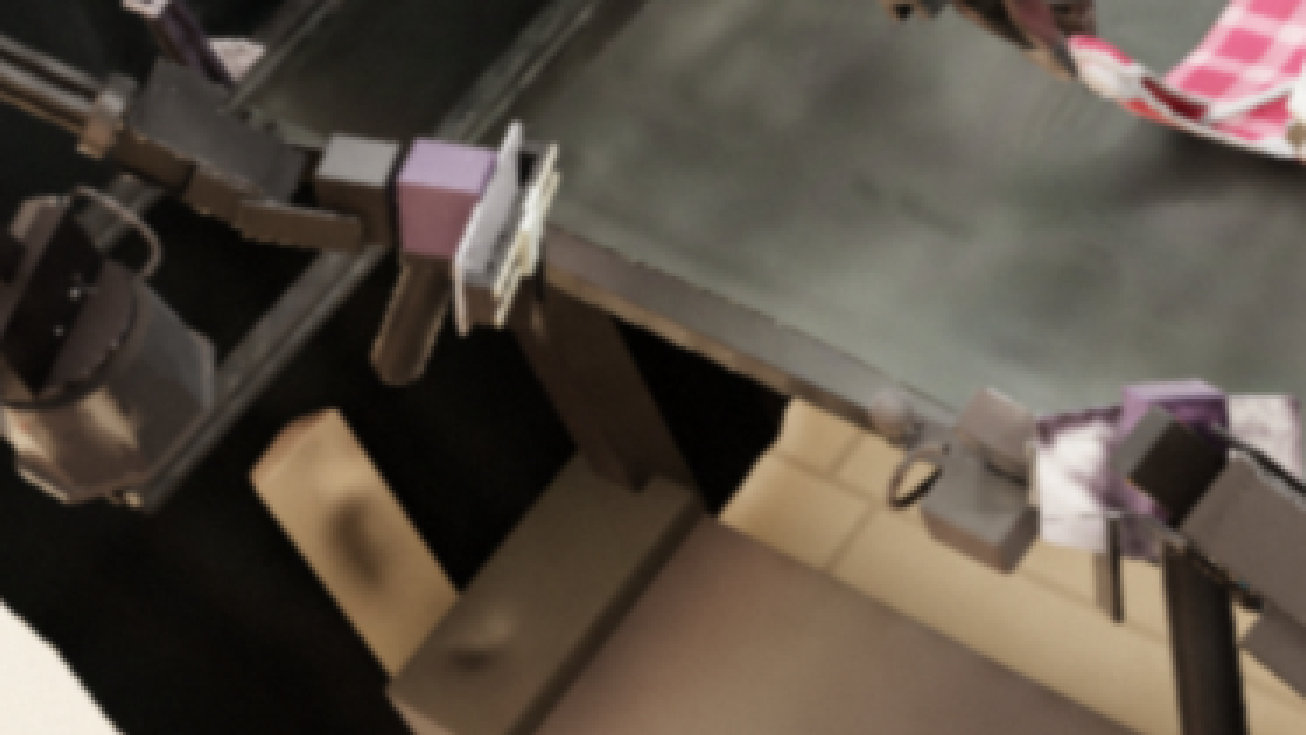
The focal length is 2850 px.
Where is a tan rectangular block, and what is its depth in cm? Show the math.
Position in the image: (323, 498)
Opposite edges: (313, 570), (400, 508)
Apparent size = sqrt((400 - 313)^2 + (570 - 508)^2) = 107 px
Physical size ≈ 7.9 cm
Depth = focal length * physical size / apparent size = 2850 * 7.9 / 107 = 210.4 cm
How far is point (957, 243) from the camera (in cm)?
154.9
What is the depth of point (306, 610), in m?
2.051
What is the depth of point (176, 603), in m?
1.974
